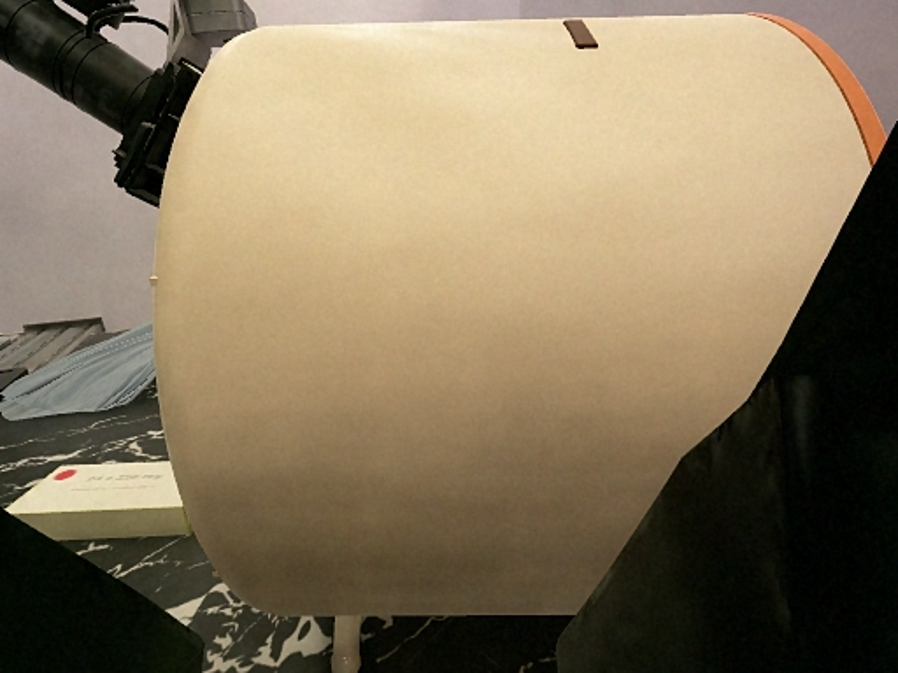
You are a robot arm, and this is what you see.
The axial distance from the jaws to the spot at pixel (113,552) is 190 mm.
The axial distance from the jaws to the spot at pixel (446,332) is 26 mm.
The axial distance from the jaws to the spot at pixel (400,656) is 130 mm.
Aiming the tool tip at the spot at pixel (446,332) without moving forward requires 10 mm to the right and 47 mm up.
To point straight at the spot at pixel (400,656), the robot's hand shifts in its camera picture down.
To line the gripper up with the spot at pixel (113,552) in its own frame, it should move 181 mm to the left and 72 mm down.
